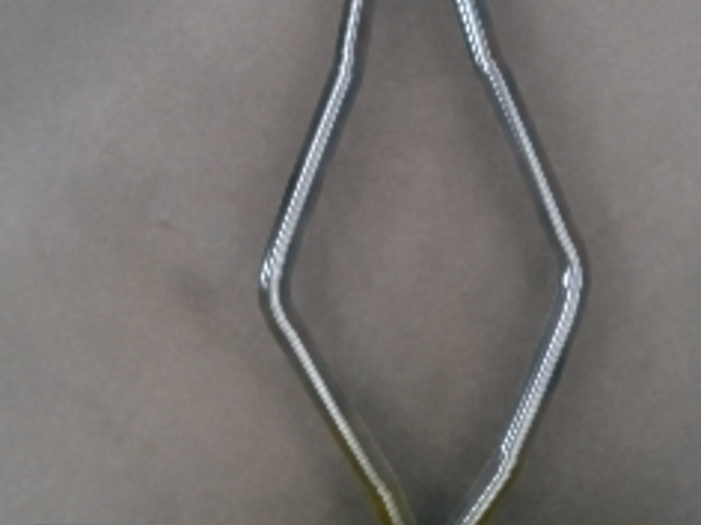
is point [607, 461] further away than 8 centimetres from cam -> Yes
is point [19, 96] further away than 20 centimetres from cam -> No
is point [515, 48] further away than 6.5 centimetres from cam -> Yes
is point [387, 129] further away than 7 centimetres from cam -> Yes
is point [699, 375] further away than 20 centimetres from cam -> No
